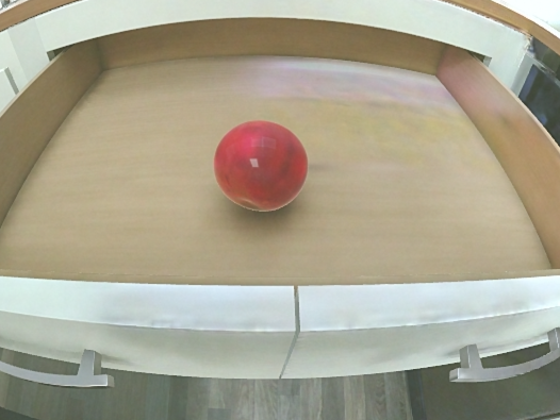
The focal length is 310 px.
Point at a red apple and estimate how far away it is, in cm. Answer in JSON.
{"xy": [274, 169], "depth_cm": 21.5}
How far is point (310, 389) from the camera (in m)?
0.84
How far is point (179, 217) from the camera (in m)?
0.28
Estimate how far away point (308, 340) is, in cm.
12.5
